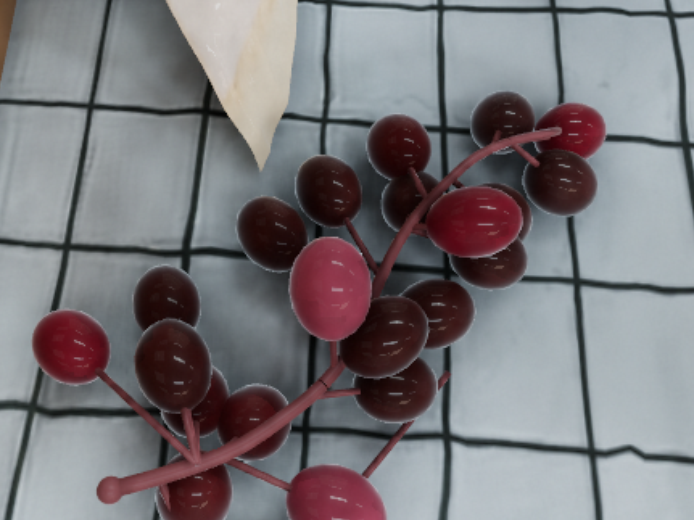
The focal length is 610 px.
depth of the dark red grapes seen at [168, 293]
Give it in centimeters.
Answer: The depth is 15.1 cm.
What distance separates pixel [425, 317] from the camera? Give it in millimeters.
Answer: It's roughly 151 mm from the lens.
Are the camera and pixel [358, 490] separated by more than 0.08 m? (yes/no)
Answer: yes
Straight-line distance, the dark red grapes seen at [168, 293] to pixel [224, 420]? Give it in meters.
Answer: About 0.034 m apart.
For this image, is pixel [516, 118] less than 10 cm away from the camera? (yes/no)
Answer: no
